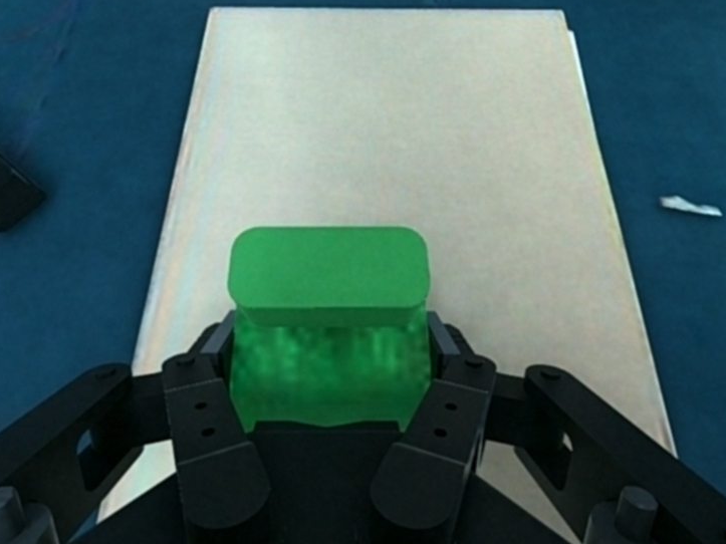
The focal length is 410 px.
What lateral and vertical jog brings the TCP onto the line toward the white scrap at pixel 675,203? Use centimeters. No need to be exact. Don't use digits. right seventeen centimetres, up four centimetres
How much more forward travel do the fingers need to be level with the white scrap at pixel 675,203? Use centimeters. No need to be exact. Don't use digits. six centimetres
